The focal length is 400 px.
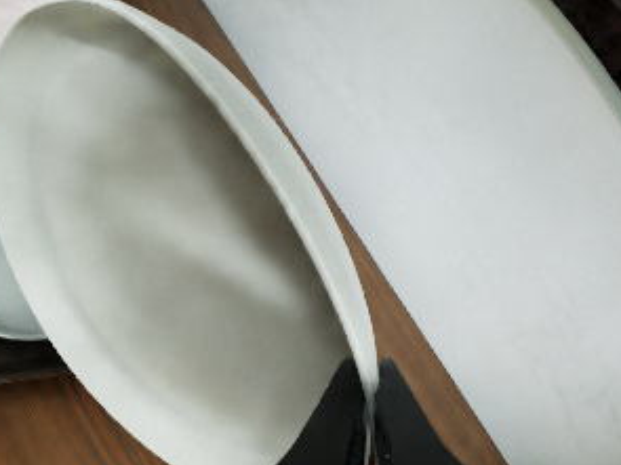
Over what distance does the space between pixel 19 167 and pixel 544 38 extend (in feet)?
1.54

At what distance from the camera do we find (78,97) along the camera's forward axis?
105 millimetres

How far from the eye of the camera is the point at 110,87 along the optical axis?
0.10m

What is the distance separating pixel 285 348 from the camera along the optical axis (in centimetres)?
10.2

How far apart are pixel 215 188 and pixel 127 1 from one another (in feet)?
1.81

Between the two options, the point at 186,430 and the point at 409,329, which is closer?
the point at 186,430

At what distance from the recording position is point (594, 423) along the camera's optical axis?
0.39 m

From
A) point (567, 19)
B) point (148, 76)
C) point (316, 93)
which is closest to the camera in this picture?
point (148, 76)

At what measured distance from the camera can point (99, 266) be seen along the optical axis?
0.459 ft

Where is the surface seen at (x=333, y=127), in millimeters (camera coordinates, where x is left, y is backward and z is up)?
(-29, -522, 142)

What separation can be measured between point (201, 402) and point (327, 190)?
0.42m

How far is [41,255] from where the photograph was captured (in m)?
0.17

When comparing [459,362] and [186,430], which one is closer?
[186,430]

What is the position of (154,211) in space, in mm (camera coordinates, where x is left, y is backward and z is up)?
(44, -105, 6)

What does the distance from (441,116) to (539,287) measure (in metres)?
0.24

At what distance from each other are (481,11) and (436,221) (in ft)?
0.87

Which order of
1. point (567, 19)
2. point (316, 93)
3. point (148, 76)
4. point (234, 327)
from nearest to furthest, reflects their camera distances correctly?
point (148, 76)
point (234, 327)
point (567, 19)
point (316, 93)

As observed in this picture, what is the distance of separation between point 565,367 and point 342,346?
468 mm

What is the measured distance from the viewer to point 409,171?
47.6cm

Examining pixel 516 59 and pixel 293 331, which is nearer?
pixel 293 331

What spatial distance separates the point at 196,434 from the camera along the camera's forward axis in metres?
0.16

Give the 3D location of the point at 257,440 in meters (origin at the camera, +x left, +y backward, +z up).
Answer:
(0.023, -0.139, -0.080)

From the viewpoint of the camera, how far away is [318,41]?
0.51m
